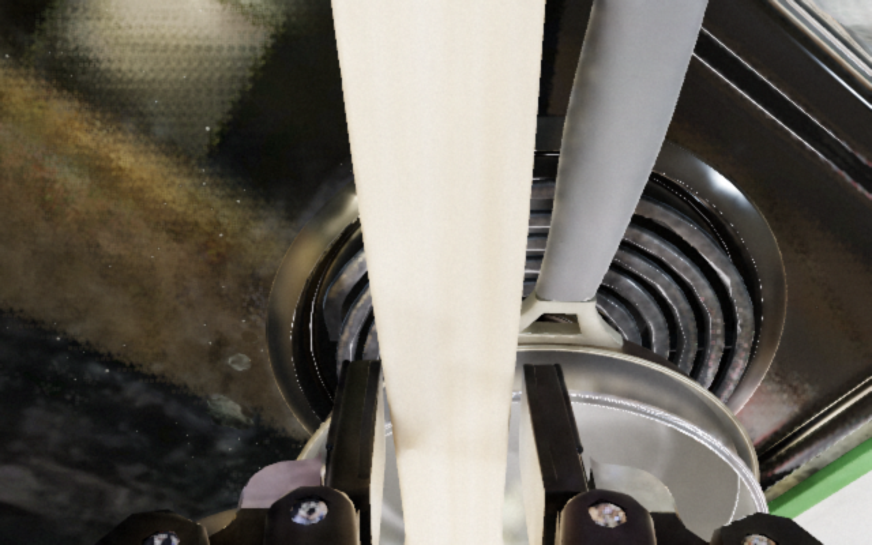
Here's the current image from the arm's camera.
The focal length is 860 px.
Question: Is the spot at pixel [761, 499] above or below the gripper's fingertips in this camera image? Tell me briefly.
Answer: In the camera image, the spot at pixel [761, 499] is below the gripper's fingertips.

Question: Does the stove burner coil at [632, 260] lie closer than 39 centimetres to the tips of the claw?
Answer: Yes

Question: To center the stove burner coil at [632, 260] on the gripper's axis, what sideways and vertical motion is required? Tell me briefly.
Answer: Move 7.8 centimetres right and 5.4 centimetres down.

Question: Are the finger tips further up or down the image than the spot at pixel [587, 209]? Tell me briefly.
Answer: In the image, the finger tips appear further down.

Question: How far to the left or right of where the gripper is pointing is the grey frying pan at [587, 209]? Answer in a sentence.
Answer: The lateral move that lines the hand up with the grey frying pan at [587, 209] is 4.2 centimetres right.

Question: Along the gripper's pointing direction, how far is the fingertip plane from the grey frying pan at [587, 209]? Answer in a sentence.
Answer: The grey frying pan at [587, 209] lies ahead of the gripper tips, along the gripper axis, by 10.2 centimetres.

